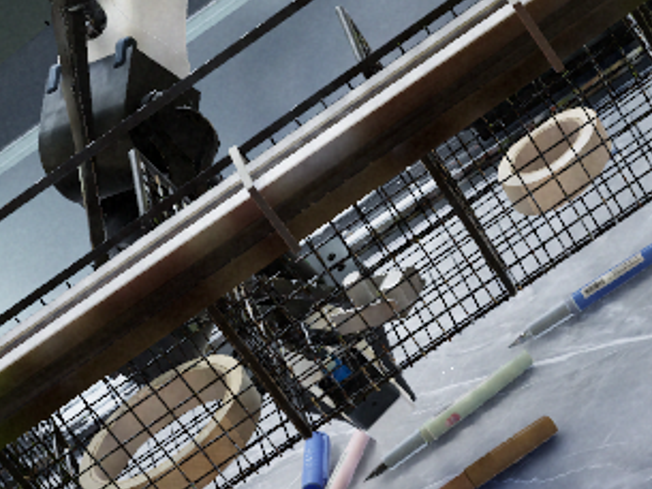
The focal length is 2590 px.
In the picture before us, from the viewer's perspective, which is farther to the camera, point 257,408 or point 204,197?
point 257,408

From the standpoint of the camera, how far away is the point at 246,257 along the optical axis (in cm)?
102.2

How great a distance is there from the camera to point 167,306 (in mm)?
1026

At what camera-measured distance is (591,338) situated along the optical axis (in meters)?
1.566

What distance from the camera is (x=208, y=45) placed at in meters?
2.299

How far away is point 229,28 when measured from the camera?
7.548 ft

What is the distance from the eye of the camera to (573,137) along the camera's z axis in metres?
1.146

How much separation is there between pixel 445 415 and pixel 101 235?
30.8cm

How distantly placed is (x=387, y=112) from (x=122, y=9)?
0.464m

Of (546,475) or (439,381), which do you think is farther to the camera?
(439,381)

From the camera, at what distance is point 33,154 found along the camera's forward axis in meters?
2.343

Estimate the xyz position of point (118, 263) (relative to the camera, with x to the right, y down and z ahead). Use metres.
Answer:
(-0.083, 0.008, 1.035)

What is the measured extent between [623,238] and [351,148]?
649 millimetres

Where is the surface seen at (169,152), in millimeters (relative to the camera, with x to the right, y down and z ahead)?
(-85, -50, 1409)

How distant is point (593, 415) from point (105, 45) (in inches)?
13.89

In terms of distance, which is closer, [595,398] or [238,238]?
[238,238]

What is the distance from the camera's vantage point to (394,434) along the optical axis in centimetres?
161.2
